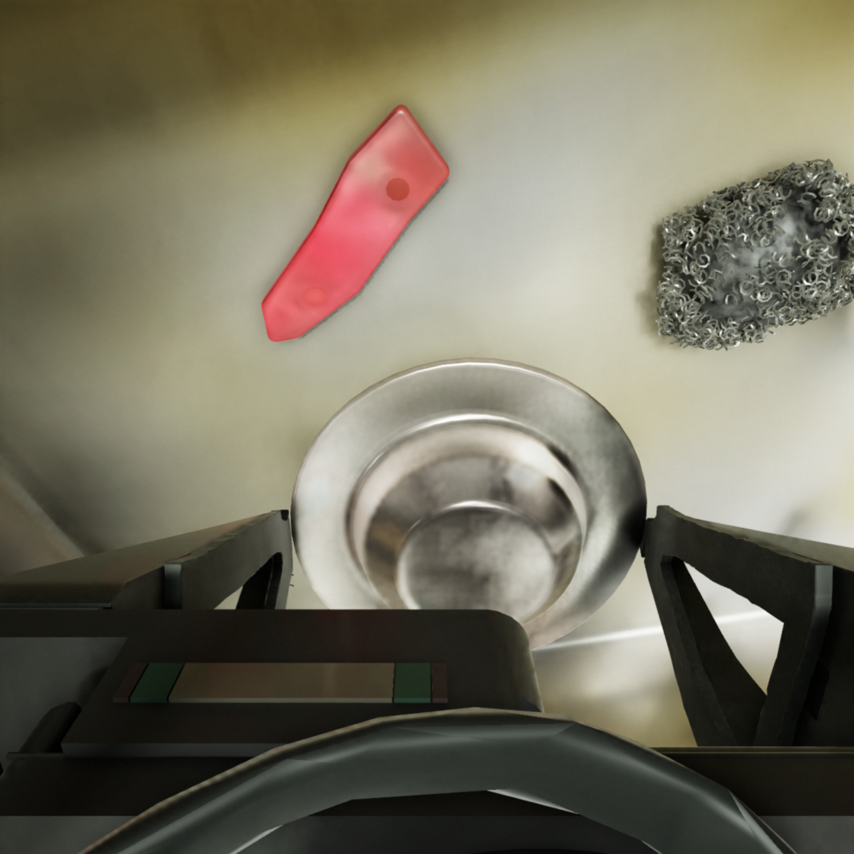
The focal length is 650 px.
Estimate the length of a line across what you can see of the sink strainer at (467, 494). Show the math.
True size: about 8.4 cm
Opposite edges: (302, 460), (643, 530)
Size in pixels = sqrt((643 - 302)^2 + (530 - 460)^2) = 348 px
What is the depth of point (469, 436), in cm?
14.2
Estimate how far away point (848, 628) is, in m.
0.09
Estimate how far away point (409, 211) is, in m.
0.22
